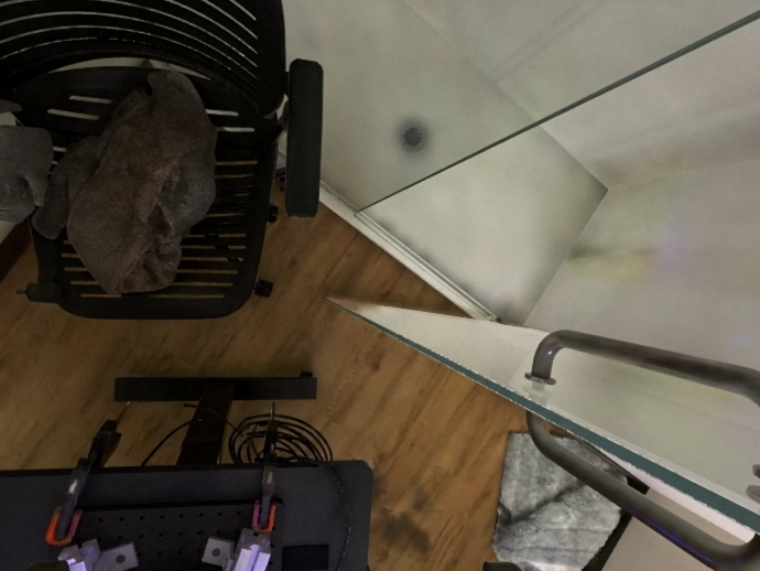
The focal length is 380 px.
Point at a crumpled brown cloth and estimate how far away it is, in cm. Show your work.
Position in the image: (109, 238)
Edges: (118, 122), (130, 291)
Size in the image = √((130 − 118)² + (291 − 122)²) = 169 px
Physical size ≈ 30.2 cm
Depth = focal length × physical size / size in the image = 380 × 30.2 / 169 = 67.9 cm
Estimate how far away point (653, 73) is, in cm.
104.9
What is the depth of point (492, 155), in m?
1.425
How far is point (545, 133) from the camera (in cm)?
146.5
